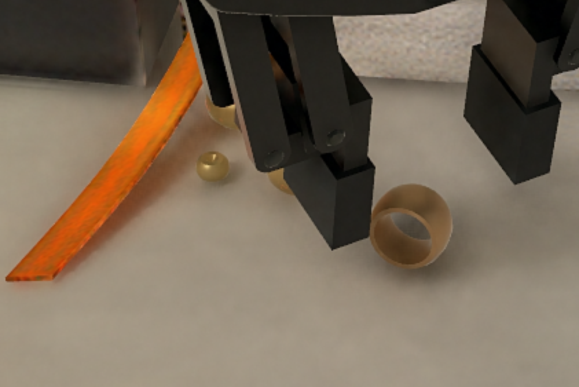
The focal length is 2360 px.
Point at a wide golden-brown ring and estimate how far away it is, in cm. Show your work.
Position in the image: (392, 200)
Edges: (411, 183), (411, 268)
Span in pixels = 268 - 183 = 85 px
Real span ≈ 1.4 cm
Depth = focal length · real span / span in pixels = 2360 · 1.4 / 85 = 38.9 cm
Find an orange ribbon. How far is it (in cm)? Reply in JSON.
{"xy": [187, 73], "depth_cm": 42.6}
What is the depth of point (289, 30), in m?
0.341
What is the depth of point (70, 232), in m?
0.406
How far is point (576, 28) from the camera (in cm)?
37.4
